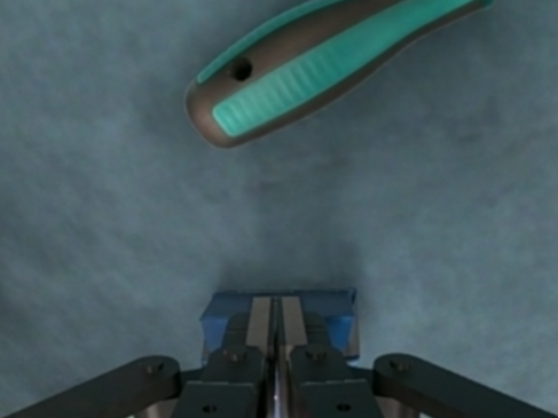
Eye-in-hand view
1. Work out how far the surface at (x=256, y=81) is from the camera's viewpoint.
11.6 centimeters.
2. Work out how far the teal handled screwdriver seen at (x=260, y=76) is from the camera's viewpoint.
11.6 centimeters.
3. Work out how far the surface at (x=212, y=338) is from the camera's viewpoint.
15.8 centimeters.
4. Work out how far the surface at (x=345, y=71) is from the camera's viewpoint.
11.6 centimeters.
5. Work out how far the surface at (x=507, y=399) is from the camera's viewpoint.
8.9 centimeters.
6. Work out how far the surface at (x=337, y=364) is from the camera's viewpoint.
10.6 centimeters.
